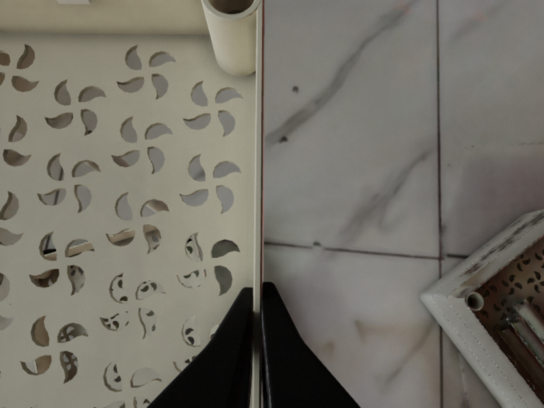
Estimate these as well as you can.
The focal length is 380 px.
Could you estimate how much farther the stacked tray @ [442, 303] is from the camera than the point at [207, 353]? 13.7 in
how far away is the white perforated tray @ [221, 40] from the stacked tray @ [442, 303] 15.9 in
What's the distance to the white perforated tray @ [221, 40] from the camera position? 4.8 in
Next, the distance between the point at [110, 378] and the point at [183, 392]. 16.4 in
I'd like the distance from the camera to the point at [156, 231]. 17.7 in
